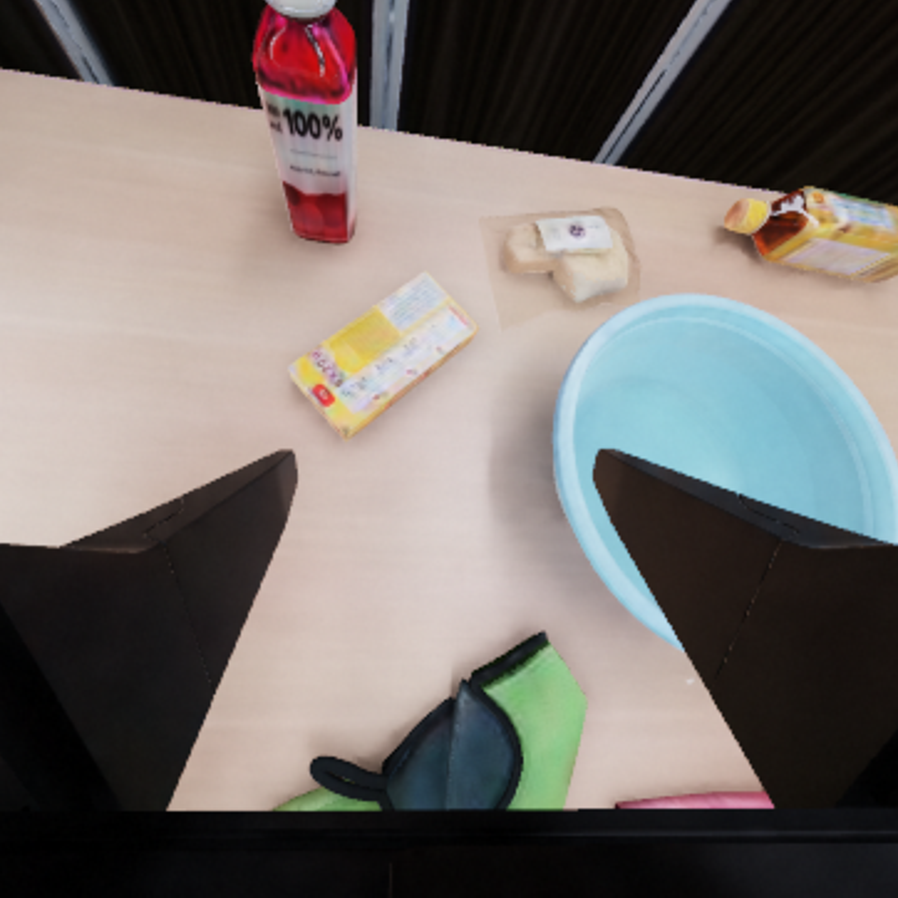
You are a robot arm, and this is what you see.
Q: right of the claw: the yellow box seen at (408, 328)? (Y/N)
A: N
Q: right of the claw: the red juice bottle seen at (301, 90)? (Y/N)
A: N
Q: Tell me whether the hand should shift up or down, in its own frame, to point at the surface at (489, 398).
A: down
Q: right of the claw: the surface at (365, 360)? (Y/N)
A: N
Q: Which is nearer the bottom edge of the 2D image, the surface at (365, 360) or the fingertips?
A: the fingertips
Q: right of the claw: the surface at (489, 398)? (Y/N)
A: Y
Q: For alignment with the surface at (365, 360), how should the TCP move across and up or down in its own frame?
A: left: 4.8 cm, down: 2.2 cm
